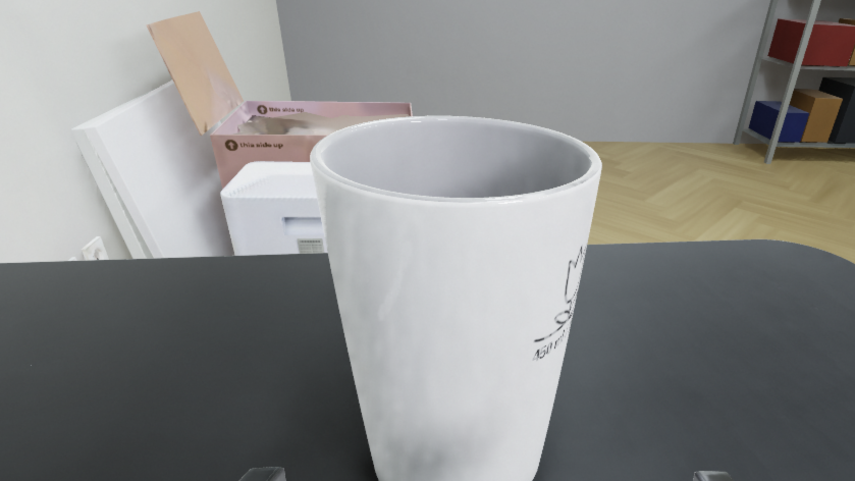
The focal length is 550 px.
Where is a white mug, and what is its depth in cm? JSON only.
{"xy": [442, 420], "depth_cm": 17.0}
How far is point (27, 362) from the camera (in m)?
0.269
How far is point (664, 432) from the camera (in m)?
0.248
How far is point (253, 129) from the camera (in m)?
1.663
